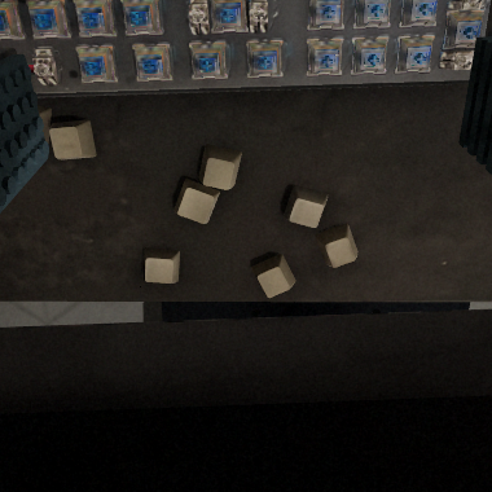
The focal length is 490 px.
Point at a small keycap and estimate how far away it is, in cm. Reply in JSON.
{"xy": [342, 250], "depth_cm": 24.8}
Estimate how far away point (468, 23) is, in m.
0.201
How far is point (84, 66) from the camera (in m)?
0.207
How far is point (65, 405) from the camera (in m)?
0.022
